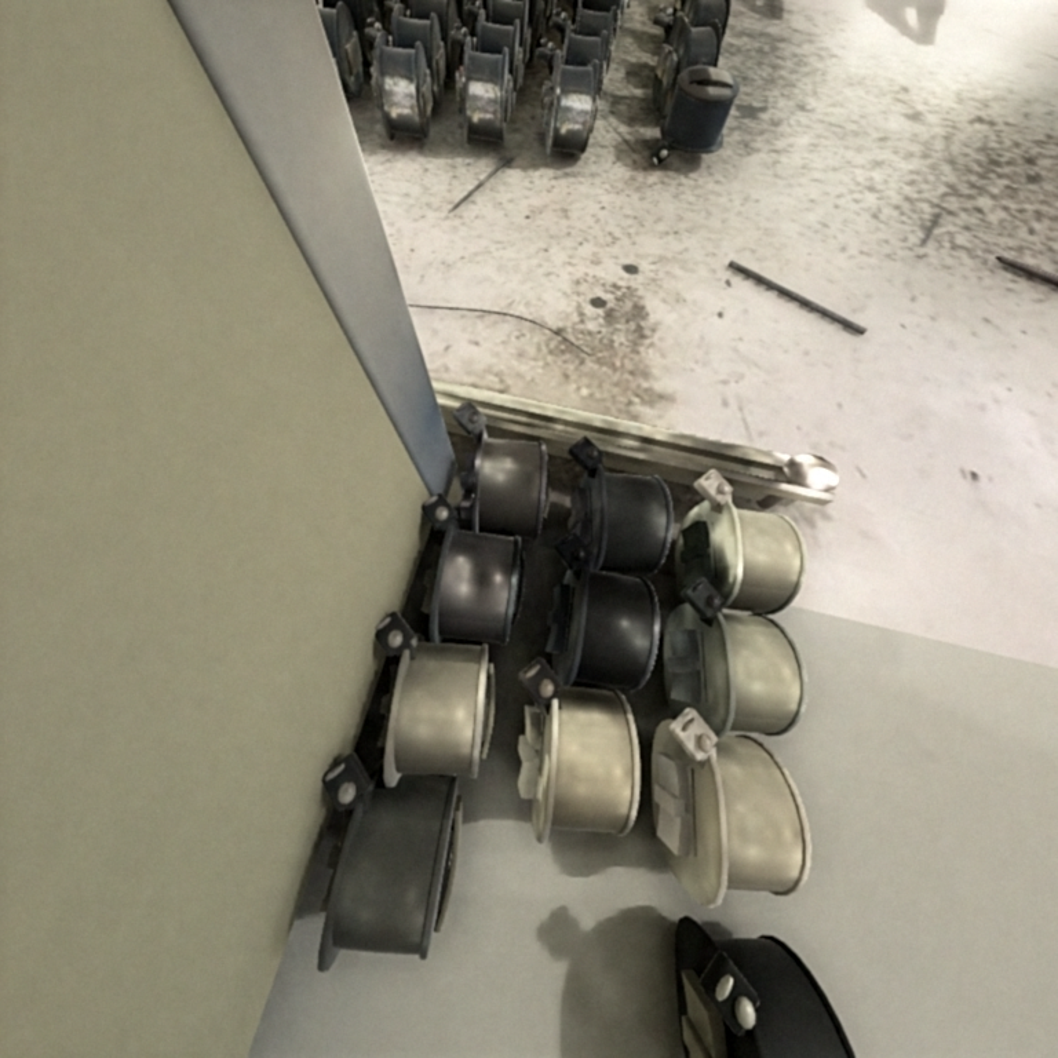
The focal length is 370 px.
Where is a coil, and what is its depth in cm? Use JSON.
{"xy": [587, 779], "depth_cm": 7.8}
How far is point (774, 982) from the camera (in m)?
0.075
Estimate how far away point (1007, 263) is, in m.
0.184
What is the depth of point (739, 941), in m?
0.084
